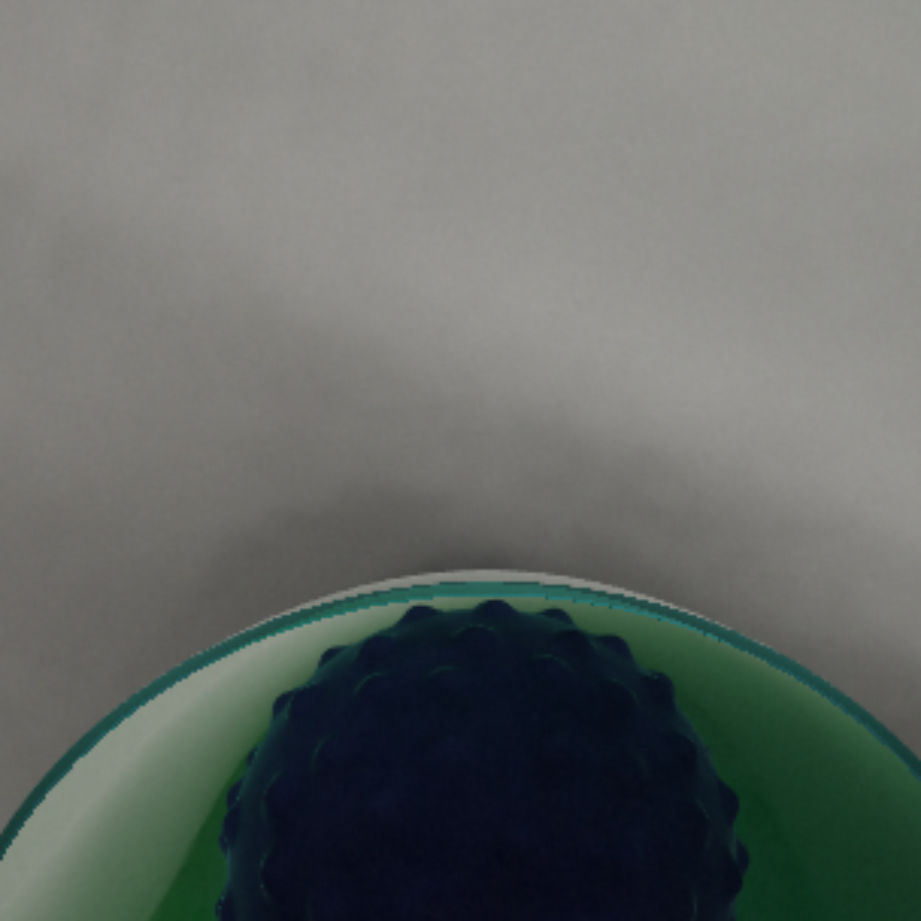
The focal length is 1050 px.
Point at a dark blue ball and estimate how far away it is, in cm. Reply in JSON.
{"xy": [368, 828], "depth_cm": 14.0}
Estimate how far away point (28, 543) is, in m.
0.213
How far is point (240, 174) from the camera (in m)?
0.201
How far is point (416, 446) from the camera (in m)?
0.210
